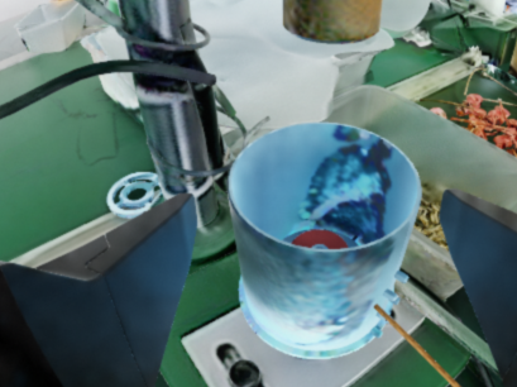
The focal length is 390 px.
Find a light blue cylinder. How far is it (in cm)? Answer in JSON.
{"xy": [324, 167], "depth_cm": 13.1}
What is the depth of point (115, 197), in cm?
31.5
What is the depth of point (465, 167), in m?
0.276
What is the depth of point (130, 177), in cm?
31.7
